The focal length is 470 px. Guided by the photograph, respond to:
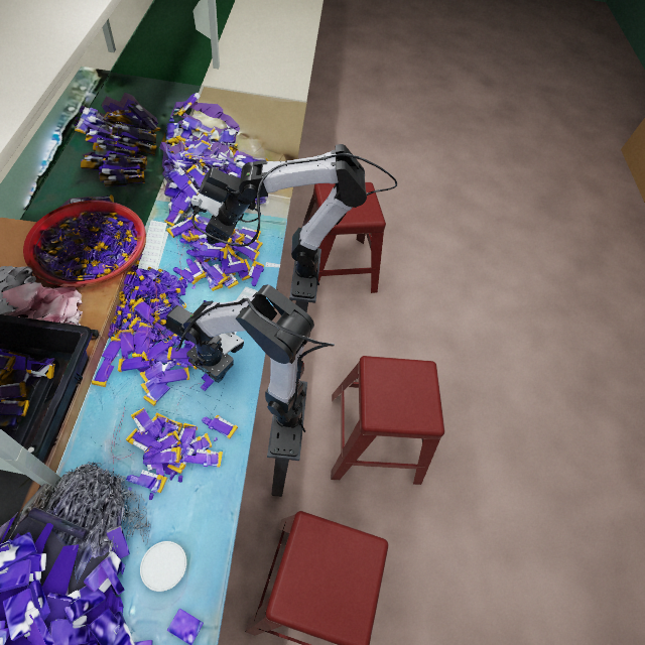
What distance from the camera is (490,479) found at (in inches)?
76.92

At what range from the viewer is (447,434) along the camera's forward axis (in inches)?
80.33

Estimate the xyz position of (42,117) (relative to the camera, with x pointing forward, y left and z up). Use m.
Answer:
(1.751, 1.040, 0.763)

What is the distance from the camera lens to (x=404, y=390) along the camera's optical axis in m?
1.626

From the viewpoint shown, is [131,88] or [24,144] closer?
[24,144]

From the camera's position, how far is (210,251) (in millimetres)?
1420

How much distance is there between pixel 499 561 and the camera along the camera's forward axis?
1781 mm

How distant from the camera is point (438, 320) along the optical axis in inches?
93.42

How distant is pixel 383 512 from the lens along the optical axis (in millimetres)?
1831

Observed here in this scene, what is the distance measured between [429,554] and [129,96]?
6.959ft

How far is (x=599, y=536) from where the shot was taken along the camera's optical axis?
1.877 metres

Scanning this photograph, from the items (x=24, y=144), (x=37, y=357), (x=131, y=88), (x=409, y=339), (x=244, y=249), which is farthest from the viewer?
(x=409, y=339)

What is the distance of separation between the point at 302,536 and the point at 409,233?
184.4 centimetres

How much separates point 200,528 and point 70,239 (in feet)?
2.899

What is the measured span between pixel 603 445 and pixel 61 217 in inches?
90.84

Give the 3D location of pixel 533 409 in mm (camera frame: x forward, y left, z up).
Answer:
(2157, -967, -399)

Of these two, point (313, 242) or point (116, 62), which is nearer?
point (313, 242)
